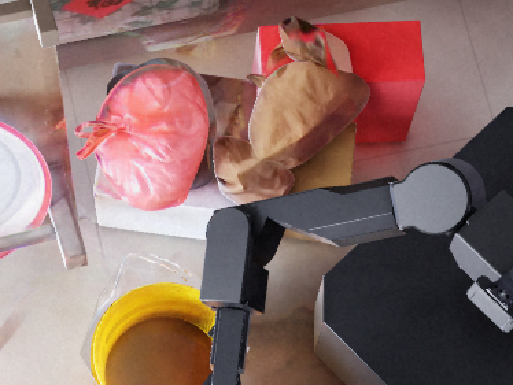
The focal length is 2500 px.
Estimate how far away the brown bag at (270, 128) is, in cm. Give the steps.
Real span ≈ 29.1 cm
Edge pixels: (219, 186), (326, 68)
Apparent span = √((326 - 219)² + (186 - 68)²) = 159 px
Depth = focal length × real span / apparent span = 2500 × 29.1 / 159 = 457.5 cm
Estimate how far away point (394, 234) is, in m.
4.19
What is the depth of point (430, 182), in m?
4.10
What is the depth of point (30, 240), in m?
4.58
